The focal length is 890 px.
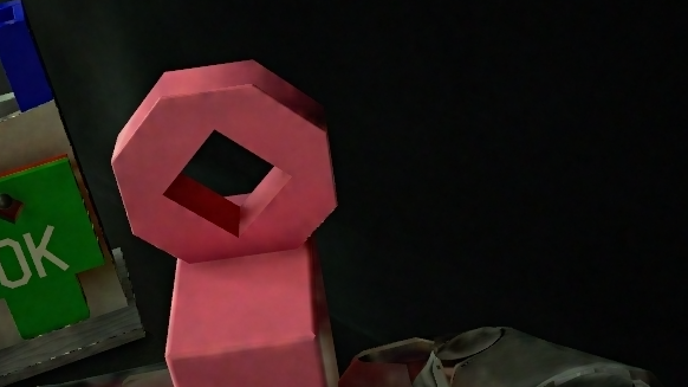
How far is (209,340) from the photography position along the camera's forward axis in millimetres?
102

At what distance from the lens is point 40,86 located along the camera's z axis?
40.8 centimetres

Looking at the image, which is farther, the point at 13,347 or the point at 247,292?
the point at 13,347

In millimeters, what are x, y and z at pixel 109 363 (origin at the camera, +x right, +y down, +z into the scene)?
(-122, 89, 463)

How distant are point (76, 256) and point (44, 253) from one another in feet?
0.048

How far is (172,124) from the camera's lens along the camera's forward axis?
10.3 centimetres

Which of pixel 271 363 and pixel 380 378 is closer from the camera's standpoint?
pixel 271 363

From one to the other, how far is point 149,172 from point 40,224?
1.074 feet

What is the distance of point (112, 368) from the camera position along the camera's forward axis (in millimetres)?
460

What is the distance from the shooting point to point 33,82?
1.331 feet

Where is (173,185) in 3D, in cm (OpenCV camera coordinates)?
(-2.1, -0.1, 11.2)

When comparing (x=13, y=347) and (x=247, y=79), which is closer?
(x=247, y=79)

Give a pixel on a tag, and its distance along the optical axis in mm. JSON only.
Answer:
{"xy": [6, 245], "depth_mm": 410}

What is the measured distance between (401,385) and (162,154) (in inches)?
1.89

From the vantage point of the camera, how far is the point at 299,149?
10.6 centimetres

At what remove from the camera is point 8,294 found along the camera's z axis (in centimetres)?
41.9

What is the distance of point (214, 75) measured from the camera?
10.4 centimetres
